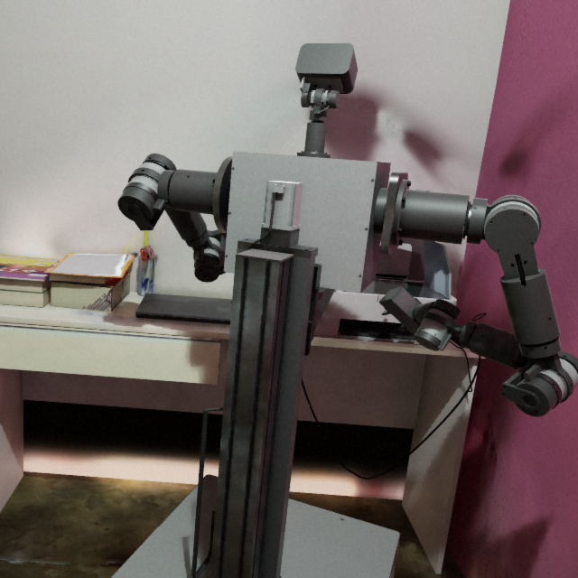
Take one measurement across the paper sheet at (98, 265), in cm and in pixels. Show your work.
Actual span ≈ 20.1 cm
Endpoints: (58, 265), (124, 265)
Apparent span = 124 - 58 = 66 px
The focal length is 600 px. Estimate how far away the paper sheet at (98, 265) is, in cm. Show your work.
Depth = focal length · actual span / apparent span = 600 · 20.1 / 66 = 182.7 cm
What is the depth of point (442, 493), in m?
1.855
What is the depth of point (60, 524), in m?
1.962
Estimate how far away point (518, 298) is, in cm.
104.5
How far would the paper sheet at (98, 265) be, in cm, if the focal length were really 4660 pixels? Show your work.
Depth = focal length · actual span / apparent span = 4660 · 20.1 / 66 = 1419.2 cm
